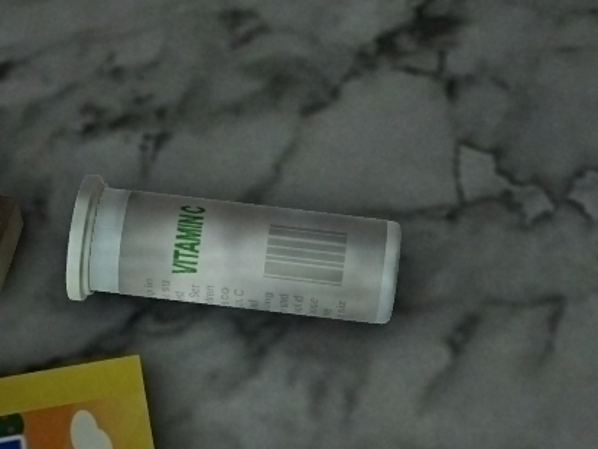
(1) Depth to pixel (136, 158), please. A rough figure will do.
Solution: ~45 cm.
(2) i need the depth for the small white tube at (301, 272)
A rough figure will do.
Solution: ~41 cm.
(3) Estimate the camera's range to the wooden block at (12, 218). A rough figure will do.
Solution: ~43 cm.
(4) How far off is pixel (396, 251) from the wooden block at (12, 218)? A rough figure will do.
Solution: ~11 cm.
